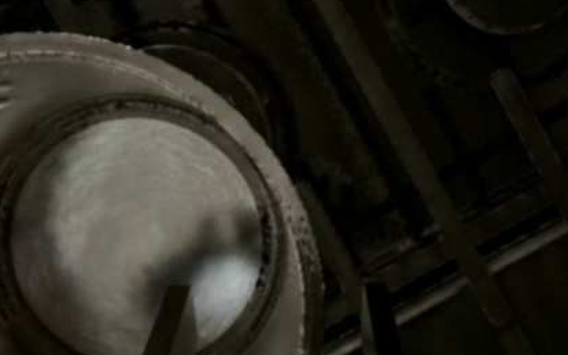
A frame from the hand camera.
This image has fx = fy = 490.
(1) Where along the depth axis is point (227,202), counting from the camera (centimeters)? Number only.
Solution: 21.5
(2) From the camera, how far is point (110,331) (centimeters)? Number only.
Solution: 22.4
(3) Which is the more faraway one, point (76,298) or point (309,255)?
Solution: point (76,298)
